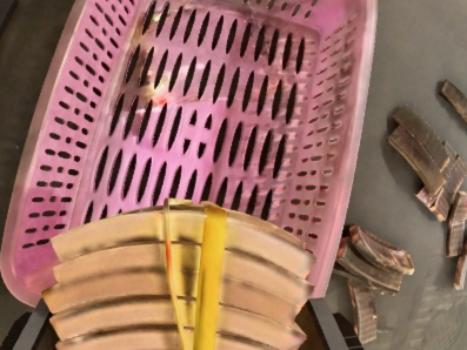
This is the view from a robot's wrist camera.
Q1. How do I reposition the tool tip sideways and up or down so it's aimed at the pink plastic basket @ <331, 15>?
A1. right: 118 millimeters / up: 117 millimeters

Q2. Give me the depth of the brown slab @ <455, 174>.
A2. 247 millimeters

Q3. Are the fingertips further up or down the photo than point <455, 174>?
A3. down

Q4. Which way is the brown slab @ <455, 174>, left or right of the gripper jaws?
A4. right

